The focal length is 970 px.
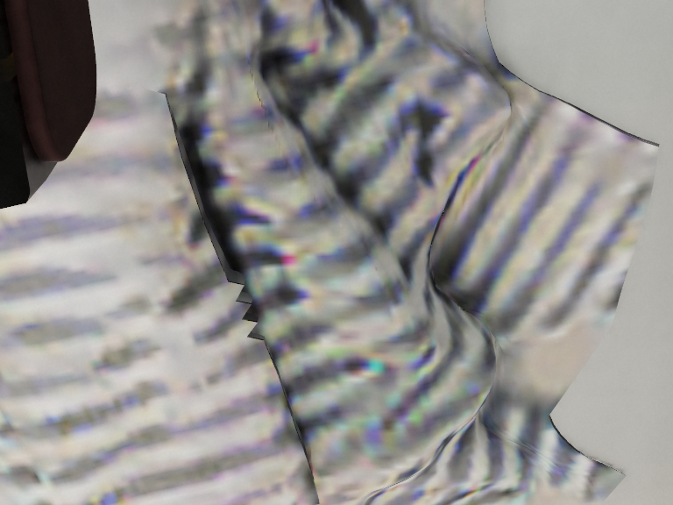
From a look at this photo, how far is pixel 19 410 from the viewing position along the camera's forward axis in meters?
0.24

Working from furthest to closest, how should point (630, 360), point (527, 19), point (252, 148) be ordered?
point (630, 360) → point (527, 19) → point (252, 148)

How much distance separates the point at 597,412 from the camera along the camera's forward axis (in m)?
0.30

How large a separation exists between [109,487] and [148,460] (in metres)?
0.01

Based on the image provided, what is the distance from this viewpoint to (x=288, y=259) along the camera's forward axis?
24.4cm

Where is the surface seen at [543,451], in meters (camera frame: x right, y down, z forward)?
(0.066, 0.063, 0.307)

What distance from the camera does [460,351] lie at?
0.26m

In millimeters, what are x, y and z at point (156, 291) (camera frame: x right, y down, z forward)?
(-43, 9, 232)

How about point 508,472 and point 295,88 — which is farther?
point 508,472

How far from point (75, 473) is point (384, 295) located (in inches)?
3.55

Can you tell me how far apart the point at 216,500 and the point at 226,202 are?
0.259ft

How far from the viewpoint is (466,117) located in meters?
0.25

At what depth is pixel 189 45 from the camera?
0.705ft

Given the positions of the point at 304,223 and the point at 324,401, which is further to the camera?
the point at 324,401

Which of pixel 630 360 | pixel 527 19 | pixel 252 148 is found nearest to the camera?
pixel 252 148

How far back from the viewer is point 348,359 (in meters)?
0.26

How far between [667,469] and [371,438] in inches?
4.38

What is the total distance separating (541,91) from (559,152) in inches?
0.70

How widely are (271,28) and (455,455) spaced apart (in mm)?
141

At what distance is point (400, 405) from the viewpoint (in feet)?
0.84

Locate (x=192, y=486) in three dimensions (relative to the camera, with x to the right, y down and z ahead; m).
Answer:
(-0.037, 0.061, 0.255)

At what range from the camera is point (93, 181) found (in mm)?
225
